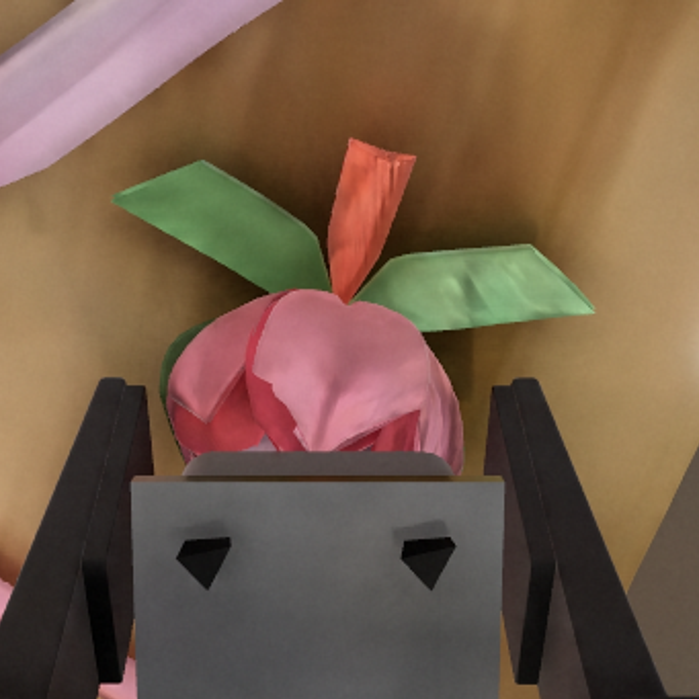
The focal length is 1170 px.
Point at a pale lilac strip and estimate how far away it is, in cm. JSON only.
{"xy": [85, 78], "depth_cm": 18.1}
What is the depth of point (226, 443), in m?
0.169
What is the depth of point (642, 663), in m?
0.130
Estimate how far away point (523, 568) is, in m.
0.150
